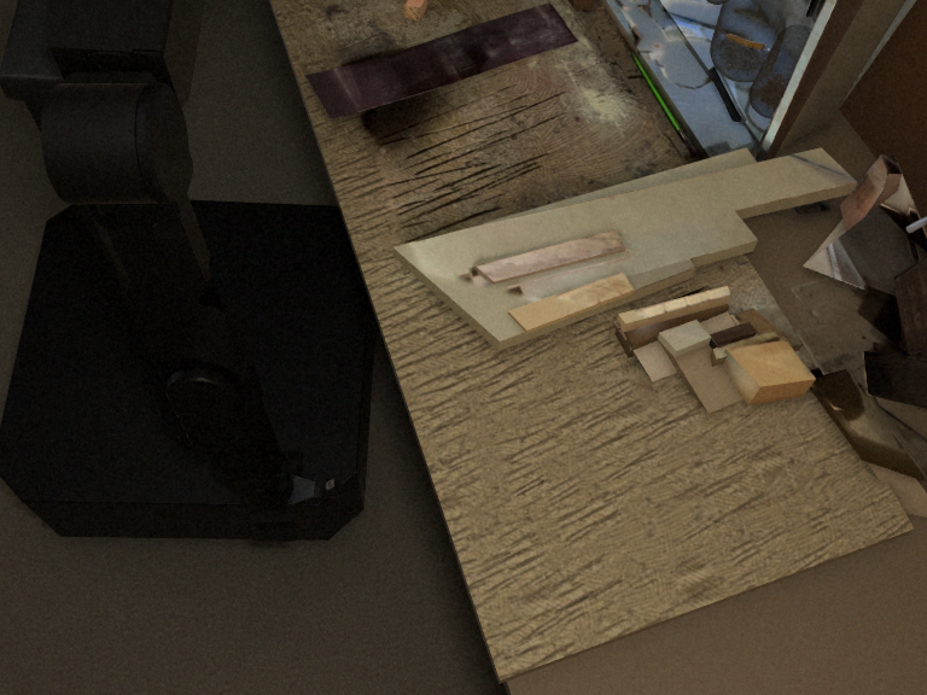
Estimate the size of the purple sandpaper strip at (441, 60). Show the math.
Real span ≈ 40.1 cm
Edge pixels: (318, 98), (565, 24)
Span in the image = √((565 − 318)² + (98 − 24)²) = 258 px
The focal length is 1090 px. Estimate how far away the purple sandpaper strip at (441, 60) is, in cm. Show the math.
Depth = focal length × real span / span in the image = 1090 × 40.1 / 258 = 169.4 cm
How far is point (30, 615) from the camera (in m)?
1.97
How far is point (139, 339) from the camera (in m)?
1.95
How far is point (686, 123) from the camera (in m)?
1.65
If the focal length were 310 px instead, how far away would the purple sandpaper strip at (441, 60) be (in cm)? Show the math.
Depth = focal length × real span / span in the image = 310 × 40.1 / 258 = 48.2 cm
